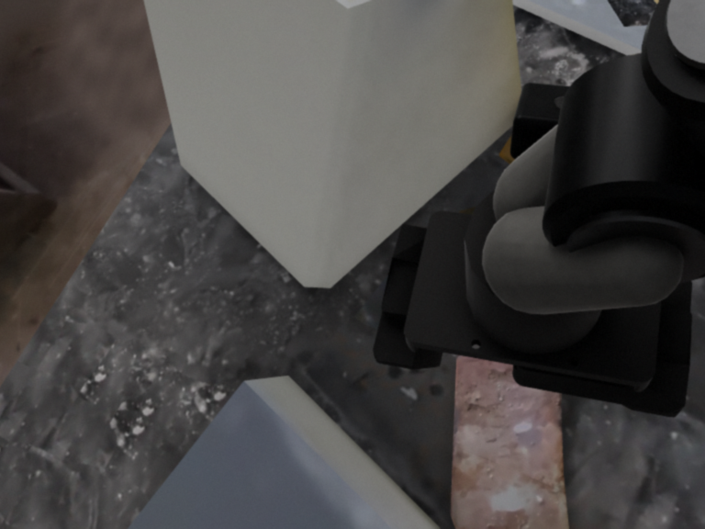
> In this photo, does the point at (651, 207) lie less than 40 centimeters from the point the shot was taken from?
yep
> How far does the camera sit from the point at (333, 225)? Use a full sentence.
From the viewpoint of this photo, the point at (333, 225) is 48.3 centimeters away.
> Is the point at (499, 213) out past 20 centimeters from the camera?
yep
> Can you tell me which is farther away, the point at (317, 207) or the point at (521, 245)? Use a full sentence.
In terms of distance to the camera, between the point at (317, 207) and the point at (521, 245) the larger belongs to the point at (317, 207).
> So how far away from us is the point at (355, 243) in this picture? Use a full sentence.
The point at (355, 243) sits 51.7 centimeters from the camera.
